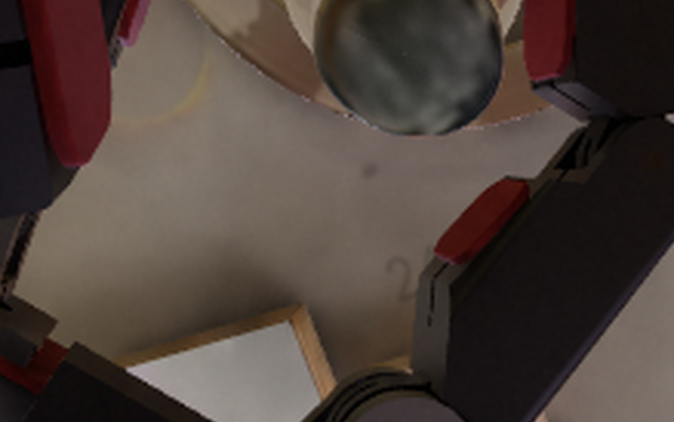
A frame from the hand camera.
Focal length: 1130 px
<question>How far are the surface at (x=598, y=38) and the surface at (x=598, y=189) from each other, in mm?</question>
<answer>36 millimeters.</answer>
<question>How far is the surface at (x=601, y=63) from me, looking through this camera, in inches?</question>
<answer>10.6 inches.</answer>
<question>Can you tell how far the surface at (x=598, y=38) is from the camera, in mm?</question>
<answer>268 millimeters.</answer>
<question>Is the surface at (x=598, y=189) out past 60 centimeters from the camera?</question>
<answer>No.</answer>
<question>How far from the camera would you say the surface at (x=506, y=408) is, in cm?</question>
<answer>26.7 centimeters.</answer>
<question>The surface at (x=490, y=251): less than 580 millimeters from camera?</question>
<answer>Yes.</answer>
